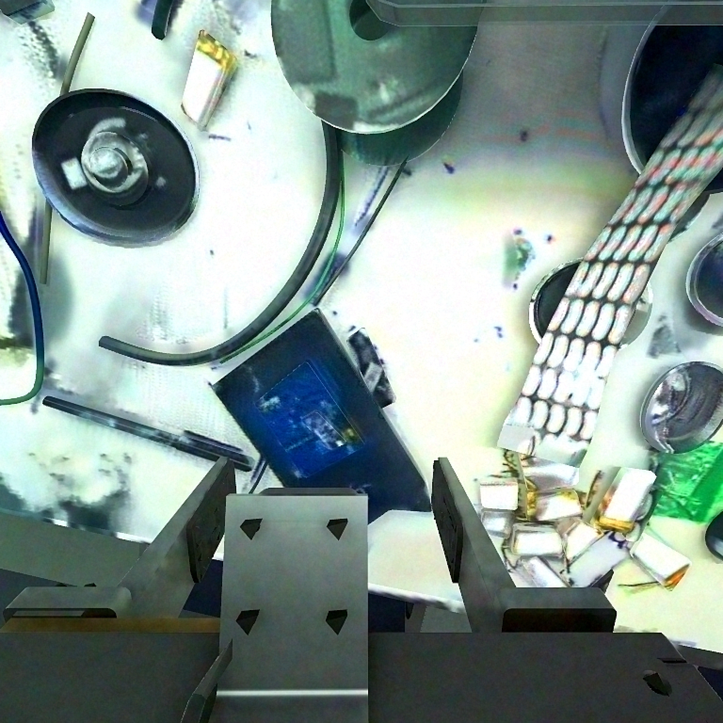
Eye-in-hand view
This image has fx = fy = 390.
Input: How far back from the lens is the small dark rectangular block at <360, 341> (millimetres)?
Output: 236 mm
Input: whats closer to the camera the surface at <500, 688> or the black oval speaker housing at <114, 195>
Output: the surface at <500, 688>
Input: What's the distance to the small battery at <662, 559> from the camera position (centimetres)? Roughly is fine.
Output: 25 cm
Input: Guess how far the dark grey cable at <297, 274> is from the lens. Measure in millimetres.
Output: 226 mm
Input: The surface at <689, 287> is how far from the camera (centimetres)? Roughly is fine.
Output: 20 cm
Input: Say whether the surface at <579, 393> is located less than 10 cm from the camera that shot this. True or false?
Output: false
